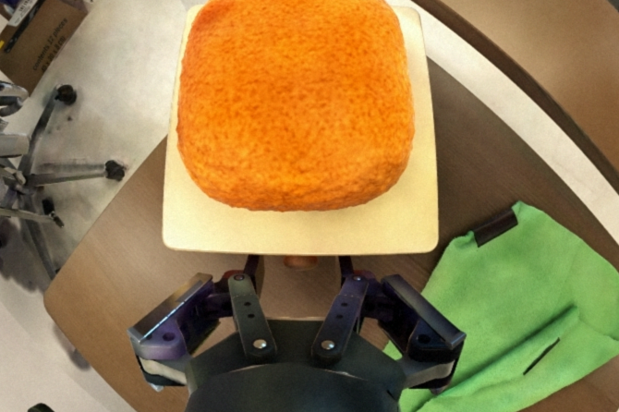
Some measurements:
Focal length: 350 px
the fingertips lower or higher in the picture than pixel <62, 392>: higher
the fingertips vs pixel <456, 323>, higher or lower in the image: higher
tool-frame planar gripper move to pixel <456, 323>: right: 136 millimeters / down: 87 millimeters
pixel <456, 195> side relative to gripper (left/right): right
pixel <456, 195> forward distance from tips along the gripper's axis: 74 millimeters
